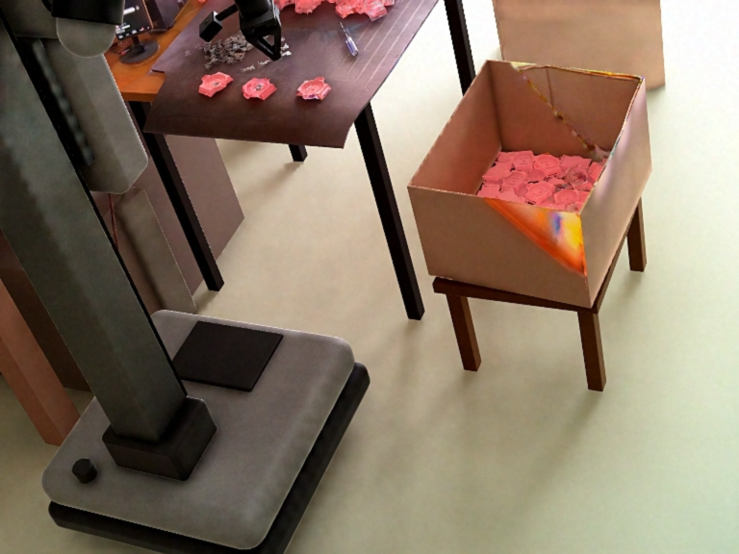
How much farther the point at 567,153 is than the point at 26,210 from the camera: 2ft.
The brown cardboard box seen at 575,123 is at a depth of 8ft.
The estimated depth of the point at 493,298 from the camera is 7ft.
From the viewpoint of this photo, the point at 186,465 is 7ft away.
